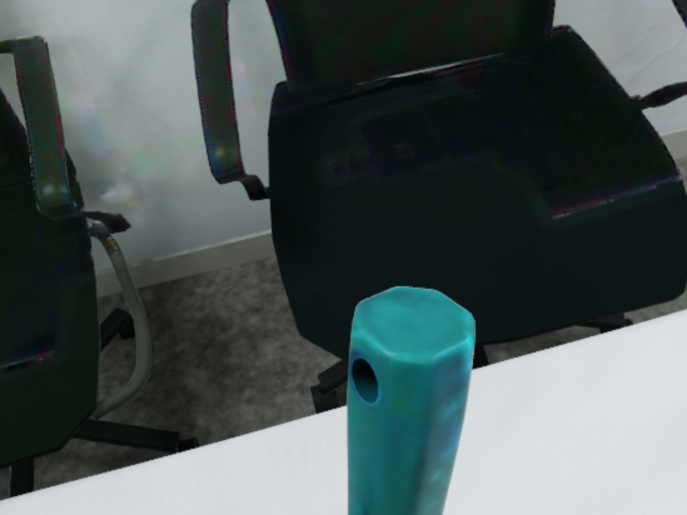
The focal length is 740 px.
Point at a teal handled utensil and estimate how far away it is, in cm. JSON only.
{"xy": [403, 473], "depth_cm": 14.5}
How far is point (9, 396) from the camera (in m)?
0.925
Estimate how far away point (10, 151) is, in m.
1.118
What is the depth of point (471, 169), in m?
1.035
